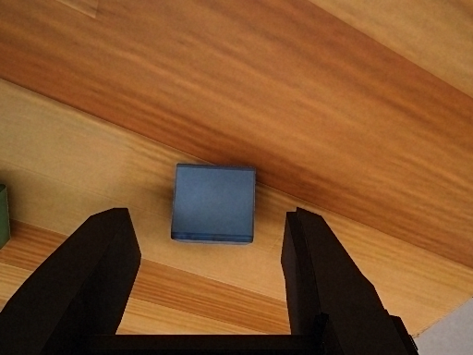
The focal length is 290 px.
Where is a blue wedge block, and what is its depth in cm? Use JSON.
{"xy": [226, 190], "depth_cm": 10.4}
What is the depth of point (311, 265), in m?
0.073
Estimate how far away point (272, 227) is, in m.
0.124
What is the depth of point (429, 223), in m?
0.123
